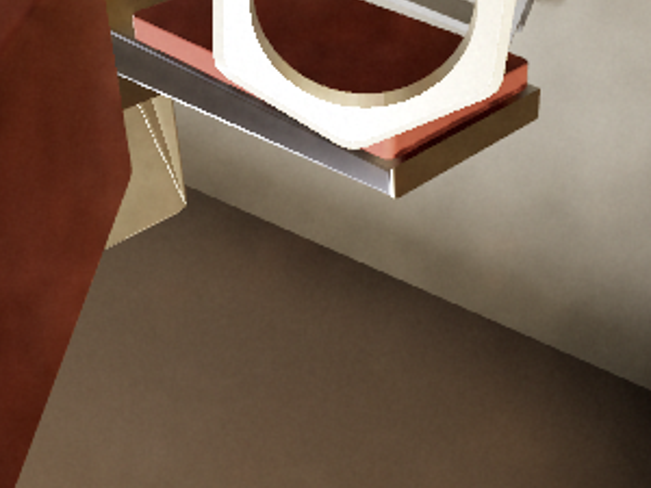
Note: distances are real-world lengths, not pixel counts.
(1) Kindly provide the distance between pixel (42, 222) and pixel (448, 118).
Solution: 1.9 inches.
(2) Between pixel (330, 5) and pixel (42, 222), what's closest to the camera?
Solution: Pixel (42, 222).
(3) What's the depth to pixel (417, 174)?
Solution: 3.9 inches.
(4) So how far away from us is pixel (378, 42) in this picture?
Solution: 4.4 inches.
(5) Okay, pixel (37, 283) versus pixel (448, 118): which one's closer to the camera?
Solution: Pixel (37, 283).
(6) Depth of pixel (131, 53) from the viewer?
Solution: 4.9 inches.
